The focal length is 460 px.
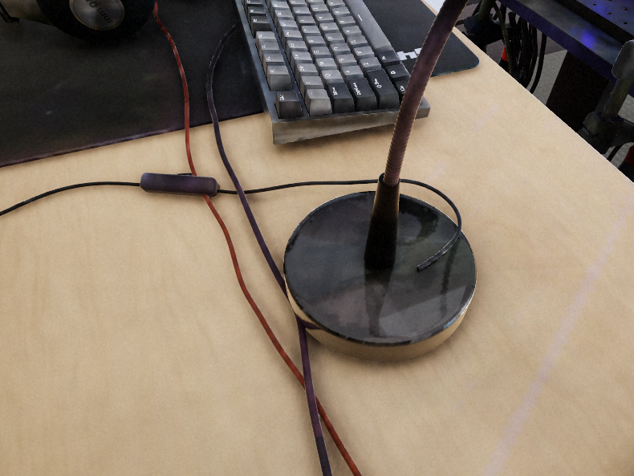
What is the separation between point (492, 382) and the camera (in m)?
0.249

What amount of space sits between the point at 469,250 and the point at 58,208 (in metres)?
0.295

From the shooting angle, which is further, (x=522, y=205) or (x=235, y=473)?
(x=522, y=205)

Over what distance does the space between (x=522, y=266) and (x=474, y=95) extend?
19.5 cm

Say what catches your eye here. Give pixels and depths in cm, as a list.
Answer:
- black gooseneck stand (339, 294): 26.5 cm

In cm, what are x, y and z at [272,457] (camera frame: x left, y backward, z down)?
(2.3, -23.0, 11.2)

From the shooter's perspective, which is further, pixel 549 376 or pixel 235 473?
pixel 549 376

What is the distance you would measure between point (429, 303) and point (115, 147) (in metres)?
0.289

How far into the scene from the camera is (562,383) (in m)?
0.247

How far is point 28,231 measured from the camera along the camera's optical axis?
1.101 ft

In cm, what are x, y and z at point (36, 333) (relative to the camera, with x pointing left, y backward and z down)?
(16.9, -28.2, 5.8)

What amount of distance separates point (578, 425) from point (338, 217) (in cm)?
18.3

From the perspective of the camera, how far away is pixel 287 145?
1.269 ft

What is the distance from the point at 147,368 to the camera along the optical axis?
26.4 cm

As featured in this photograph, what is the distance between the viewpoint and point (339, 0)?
47.7 cm

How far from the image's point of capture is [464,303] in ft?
0.845

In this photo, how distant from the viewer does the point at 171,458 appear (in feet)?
0.760

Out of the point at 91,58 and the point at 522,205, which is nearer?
the point at 522,205
